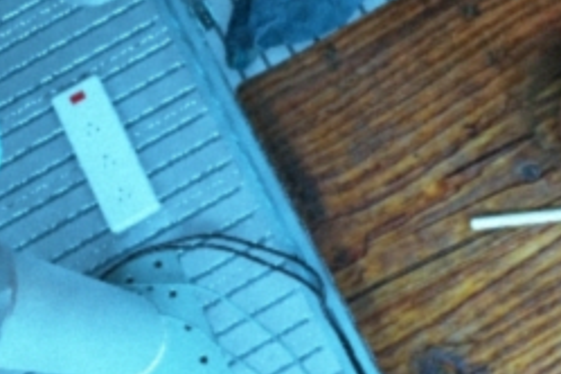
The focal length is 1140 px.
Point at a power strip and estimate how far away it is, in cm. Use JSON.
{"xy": [82, 125], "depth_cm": 159.8}
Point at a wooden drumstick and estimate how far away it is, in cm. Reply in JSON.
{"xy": [499, 219], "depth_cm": 153.6}
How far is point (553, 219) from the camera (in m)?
1.530
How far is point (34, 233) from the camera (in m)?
1.580
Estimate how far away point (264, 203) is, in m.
1.535
